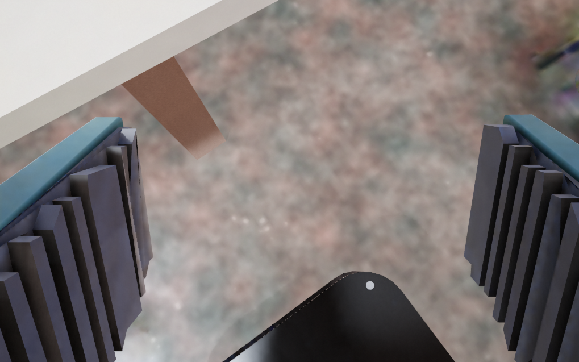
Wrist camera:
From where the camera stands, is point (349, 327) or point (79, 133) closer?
point (79, 133)
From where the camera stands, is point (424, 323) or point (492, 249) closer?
point (492, 249)
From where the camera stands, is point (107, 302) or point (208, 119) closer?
point (107, 302)
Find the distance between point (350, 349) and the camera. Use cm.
approximately 71.9 centimeters
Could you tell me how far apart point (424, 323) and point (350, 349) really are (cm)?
approximately 11.3 centimeters
